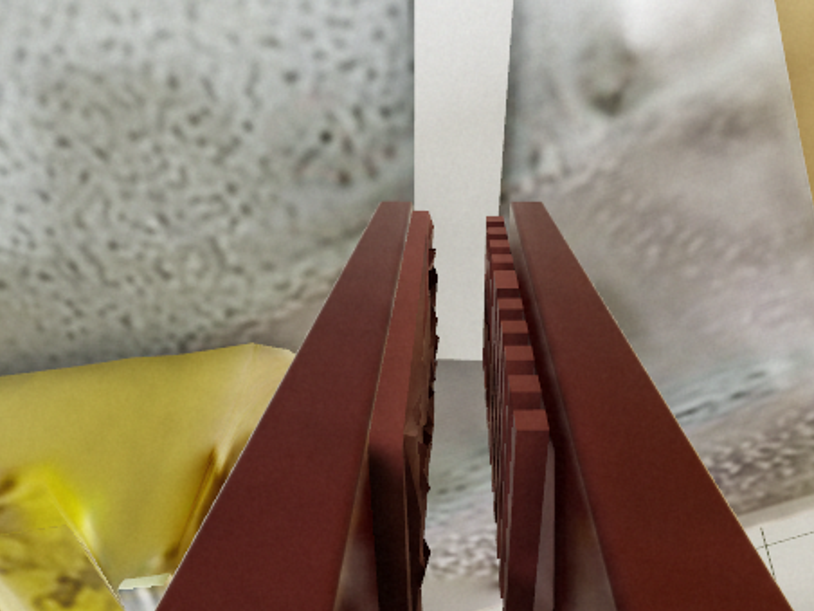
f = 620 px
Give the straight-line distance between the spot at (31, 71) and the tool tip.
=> The spot at (31, 71) is 9.1 cm away.
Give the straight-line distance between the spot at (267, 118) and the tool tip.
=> The spot at (267, 118) is 6.0 cm away.
